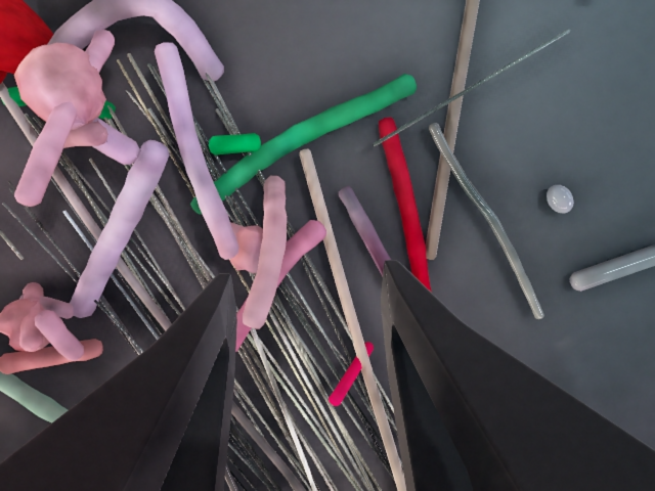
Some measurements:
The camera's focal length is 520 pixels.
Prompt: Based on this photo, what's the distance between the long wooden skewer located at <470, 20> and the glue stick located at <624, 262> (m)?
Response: approx. 0.105 metres

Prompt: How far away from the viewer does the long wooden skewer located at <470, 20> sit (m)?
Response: approx. 0.177 metres

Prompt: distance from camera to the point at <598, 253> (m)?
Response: approx. 0.199 metres

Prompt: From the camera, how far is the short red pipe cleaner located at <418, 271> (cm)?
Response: approx. 19.1 centimetres

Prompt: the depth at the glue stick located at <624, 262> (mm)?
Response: approx. 192 millimetres

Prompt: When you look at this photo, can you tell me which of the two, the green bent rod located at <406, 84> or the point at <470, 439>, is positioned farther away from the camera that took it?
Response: the green bent rod located at <406, 84>

